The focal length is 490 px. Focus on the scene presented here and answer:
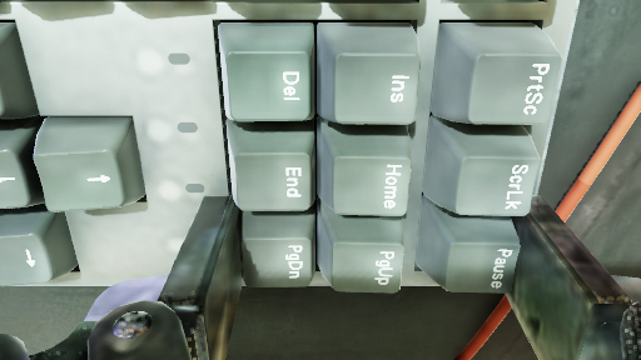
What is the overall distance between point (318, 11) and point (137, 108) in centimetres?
4.2

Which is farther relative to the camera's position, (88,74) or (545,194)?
(545,194)

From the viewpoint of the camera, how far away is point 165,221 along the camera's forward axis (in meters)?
0.112

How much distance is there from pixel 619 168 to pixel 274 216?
0.331 feet

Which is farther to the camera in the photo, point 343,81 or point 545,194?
point 545,194

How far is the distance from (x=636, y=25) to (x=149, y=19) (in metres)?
0.115

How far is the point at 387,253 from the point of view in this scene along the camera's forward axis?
101 mm

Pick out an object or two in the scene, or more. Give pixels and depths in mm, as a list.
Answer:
- orange-red cable [589,171]: 133 mm

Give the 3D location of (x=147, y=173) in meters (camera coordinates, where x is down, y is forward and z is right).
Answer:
(-0.002, 0.106, -0.038)

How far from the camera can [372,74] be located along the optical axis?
85 mm

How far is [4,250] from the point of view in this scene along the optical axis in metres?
0.104

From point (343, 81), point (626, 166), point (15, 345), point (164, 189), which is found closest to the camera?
point (15, 345)

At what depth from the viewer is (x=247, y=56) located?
8.5 centimetres

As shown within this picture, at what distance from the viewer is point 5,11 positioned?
0.301 ft

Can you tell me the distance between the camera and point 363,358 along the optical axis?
0.164 m

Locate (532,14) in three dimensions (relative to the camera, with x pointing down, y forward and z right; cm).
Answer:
(-3.1, 9.2, 4.0)

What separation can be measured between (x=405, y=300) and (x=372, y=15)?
9.4 centimetres

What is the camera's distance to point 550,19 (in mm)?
93
